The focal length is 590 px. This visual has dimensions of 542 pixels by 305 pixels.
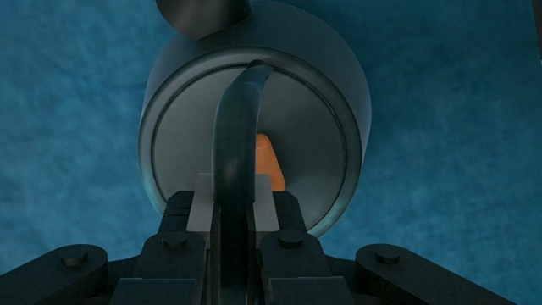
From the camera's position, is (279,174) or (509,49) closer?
(279,174)

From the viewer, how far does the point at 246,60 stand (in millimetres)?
185

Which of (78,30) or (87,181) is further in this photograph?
(87,181)

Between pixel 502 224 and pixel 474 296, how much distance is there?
0.723ft

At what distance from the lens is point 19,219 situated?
28.6 centimetres

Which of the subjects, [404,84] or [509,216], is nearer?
[404,84]

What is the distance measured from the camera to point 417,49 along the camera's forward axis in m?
0.271

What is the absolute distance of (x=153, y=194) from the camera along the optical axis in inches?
7.92

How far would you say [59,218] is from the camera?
288mm

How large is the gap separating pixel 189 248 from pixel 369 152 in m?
0.185

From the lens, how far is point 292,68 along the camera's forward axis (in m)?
0.185

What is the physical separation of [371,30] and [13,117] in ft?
0.550

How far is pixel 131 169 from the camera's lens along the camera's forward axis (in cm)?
28.2

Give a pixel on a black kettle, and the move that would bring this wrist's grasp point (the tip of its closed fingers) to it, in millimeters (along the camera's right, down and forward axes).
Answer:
(318, 44), offset (26, -55, 52)

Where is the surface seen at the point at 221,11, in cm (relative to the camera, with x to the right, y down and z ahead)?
(-1.7, -4.8, 19.9)

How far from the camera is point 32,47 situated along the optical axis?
0.854 feet

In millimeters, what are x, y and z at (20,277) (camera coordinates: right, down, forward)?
(-43, 22, 102)

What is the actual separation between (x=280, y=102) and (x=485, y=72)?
5.24 inches
